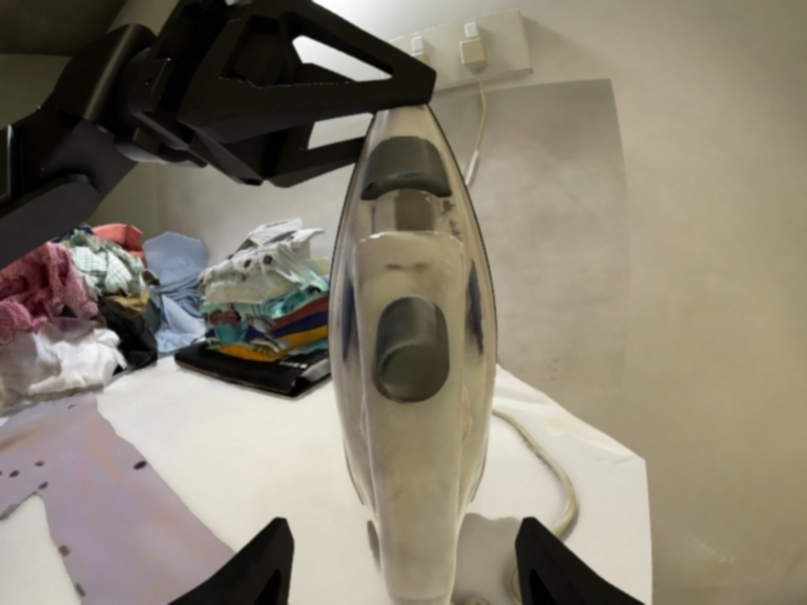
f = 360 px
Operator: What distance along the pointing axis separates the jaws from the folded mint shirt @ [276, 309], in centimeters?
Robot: 38 centimeters
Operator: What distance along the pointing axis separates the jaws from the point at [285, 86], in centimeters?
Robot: 6 centimeters
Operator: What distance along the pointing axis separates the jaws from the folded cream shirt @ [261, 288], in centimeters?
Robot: 39 centimeters
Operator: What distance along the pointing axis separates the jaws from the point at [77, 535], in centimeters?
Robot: 3 centimeters
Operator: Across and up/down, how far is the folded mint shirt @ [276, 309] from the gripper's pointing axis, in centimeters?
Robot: 17 centimeters to the left, then 6 centimeters down
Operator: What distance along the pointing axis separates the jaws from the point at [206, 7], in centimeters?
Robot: 6 centimeters
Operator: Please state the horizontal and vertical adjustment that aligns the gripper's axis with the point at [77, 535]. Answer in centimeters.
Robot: 25 centimeters to the left, then 13 centimeters down
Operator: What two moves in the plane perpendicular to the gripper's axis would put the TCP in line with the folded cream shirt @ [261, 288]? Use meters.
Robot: 0.20 meters to the left, then 0.04 meters down
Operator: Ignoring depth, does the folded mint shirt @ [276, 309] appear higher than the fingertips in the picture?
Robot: yes
